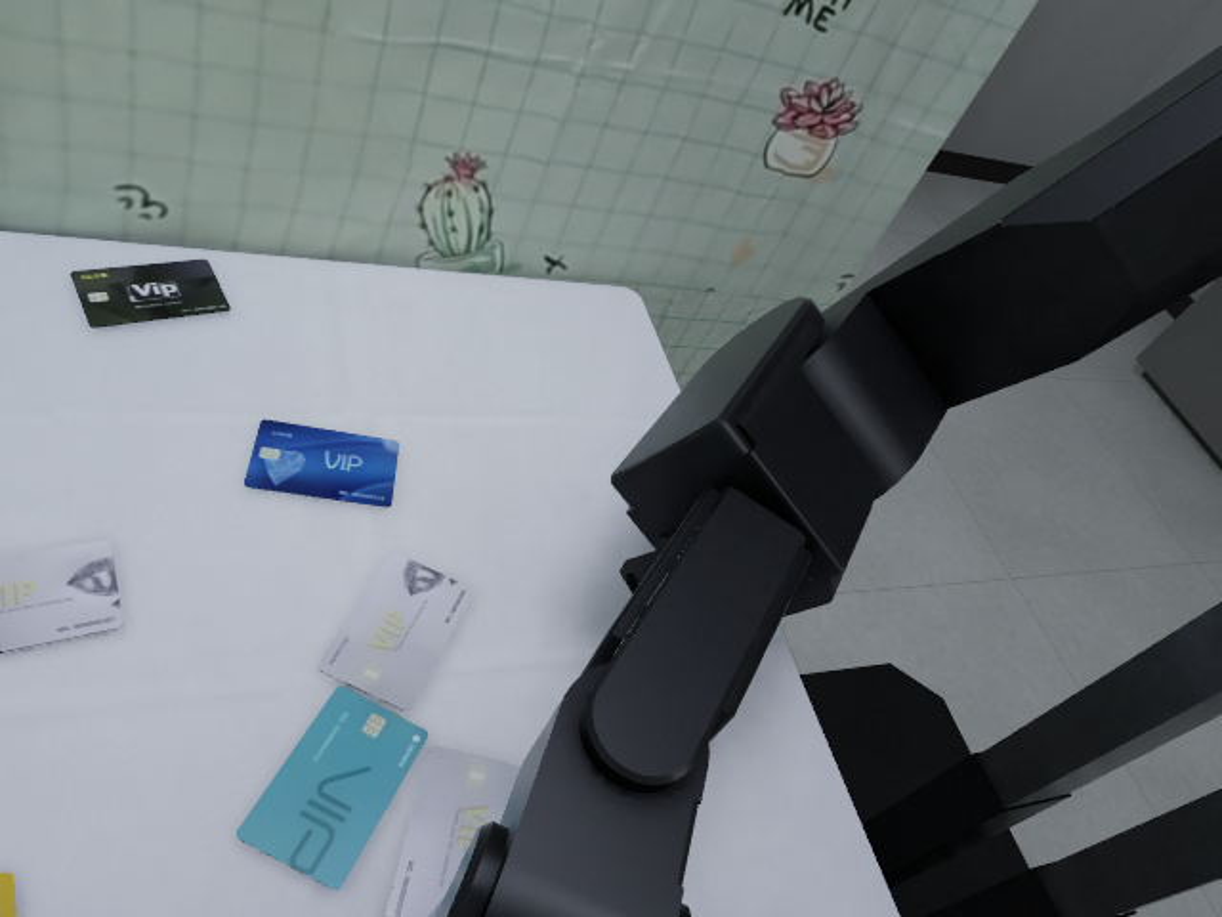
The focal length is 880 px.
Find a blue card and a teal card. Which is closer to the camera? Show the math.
Blue card: pixel (373, 480), depth ≈ 55.1 cm
Teal card: pixel (306, 826), depth ≈ 41.3 cm
Depths: 41.3 < 55.1
Answer: teal card
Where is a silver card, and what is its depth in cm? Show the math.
Pixel: (403, 610)
Edges: (355, 607), (440, 654)
Size in pixels = sqrt((440 - 355)^2 + (654 - 607)^2) = 97 px
Physical size ≈ 5.4 cm
Distance = focal length * physical size / size in pixels = 880 * 5.4 / 97 = 49.0 cm
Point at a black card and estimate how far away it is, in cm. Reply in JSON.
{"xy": [193, 289], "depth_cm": 60.5}
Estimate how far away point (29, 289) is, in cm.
56.3
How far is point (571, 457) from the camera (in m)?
0.62
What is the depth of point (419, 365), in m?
0.63
